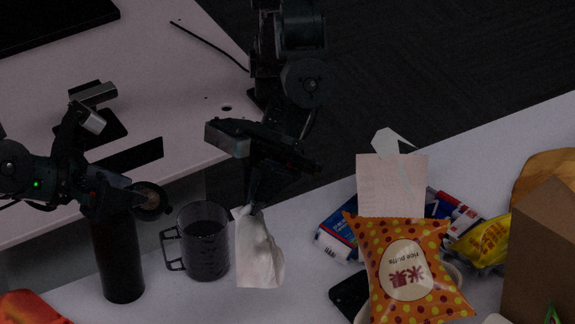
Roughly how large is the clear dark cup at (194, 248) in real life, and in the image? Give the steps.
Real size ≈ 12.0 cm
Endpoints: (192, 202), (197, 281)
Size in the image = sqrt((197 - 192)^2 + (281 - 202)^2) = 79 px
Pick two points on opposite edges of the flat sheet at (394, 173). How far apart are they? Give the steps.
Real size ≈ 11.1 cm
Endpoints: (356, 173), (427, 173)
Size in the image = 427 - 356 = 71 px
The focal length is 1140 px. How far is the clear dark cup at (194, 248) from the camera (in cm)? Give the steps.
Depth = focal length * real size / size in the image = 1140 * 12.0 / 79 = 173.2 cm
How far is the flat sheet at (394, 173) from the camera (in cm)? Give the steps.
Depth = focal length * real size / size in the image = 1140 * 11.1 / 71 = 178.2 cm
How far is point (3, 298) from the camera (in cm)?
167.7
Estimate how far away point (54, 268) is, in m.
2.101
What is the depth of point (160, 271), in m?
1.747
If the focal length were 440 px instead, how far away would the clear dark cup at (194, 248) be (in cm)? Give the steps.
Depth = focal length * real size / size in the image = 440 * 12.0 / 79 = 66.8 cm
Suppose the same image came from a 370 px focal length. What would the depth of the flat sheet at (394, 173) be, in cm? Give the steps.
Depth = focal length * real size / size in the image = 370 * 11.1 / 71 = 57.8 cm
